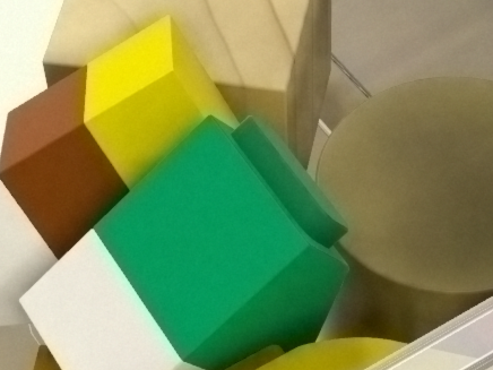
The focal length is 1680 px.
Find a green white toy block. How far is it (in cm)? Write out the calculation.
Location: (136, 304)
Opposite edges: (122, 198), (246, 356)
Apparent size = √((246 − 122)² + (356 − 198)²) = 201 px
Physical size ≈ 3.5 cm
Depth = focal length × physical size ÷ apparent size = 1680 × 3.5 ÷ 201 = 29.3 cm
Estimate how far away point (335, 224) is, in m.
0.28
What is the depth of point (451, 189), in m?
0.31
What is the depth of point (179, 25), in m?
0.34
